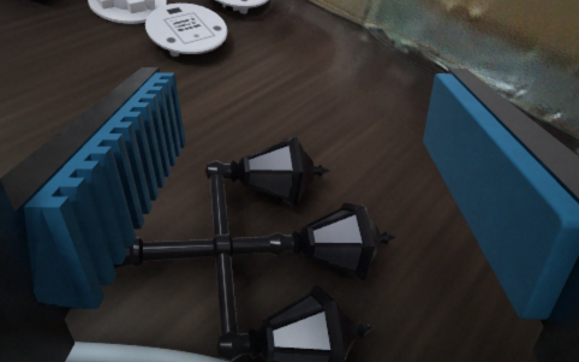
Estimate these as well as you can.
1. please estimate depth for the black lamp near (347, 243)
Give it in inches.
~5.1 inches
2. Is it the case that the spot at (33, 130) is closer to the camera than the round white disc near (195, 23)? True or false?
true
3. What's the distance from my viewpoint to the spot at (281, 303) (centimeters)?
~13.7 centimeters
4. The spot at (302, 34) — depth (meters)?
~0.230 meters
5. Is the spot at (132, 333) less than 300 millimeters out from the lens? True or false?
true
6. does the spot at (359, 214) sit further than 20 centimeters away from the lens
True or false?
false
